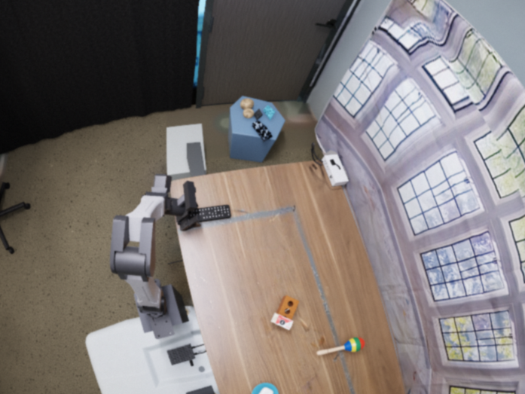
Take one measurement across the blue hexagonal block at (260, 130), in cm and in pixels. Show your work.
True span ≈ 35.8 cm
Edges: (229, 126), (279, 133)
Span in pixels = √((279 − 229)² + (133 − 126)²) = 50 px
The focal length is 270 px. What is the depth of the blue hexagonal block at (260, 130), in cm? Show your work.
Depth = focal length × true span / span in pixels = 270 × 35.8 / 50 = 193.3 cm
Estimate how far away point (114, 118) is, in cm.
188.9
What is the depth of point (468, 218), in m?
0.607
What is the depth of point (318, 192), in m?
1.137
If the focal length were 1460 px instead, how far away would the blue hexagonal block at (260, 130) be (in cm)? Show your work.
Depth = focal length × true span / span in pixels = 1460 × 35.8 / 50 = 1045.4 cm
